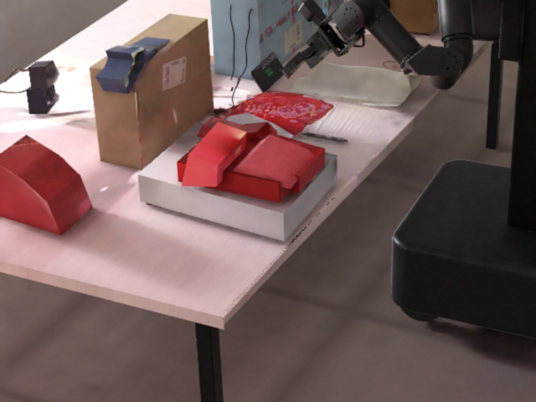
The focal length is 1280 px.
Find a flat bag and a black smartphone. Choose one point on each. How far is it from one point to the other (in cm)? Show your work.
Flat bag: at (375, 94), depth ≈ 363.2 cm
Black smartphone: at (265, 77), depth ≈ 370.2 cm
Gap in the image plane ≈ 31.9 cm
Depth gap = 370.2 - 363.2 = 7.0 cm
Straight-line distance = √(gap in the image plane² + depth gap²) = √(31.9² + 7.0²) = 32.7 cm
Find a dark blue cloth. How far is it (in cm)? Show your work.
Location: (123, 59)
Edge pixels: (113, 46), (142, 69)
Size in pixels = √((142 - 113)² + (69 - 46)²) = 37 px
Actual size ≈ 9.4 cm
Depth = focal length × actual size / size in pixels = 1280 × 9.4 / 37 = 325.2 cm
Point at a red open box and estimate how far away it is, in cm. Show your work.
Location: (287, 165)
Edge pixels: (191, 148), (318, 170)
Size in pixels = √((318 - 191)² + (170 - 148)²) = 129 px
Actual size ≈ 31.0 cm
Depth = focal length × actual size / size in pixels = 1280 × 31.0 / 129 = 307.6 cm
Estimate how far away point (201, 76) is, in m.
3.493
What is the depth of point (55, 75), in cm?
357.3
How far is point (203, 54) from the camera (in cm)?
348.3
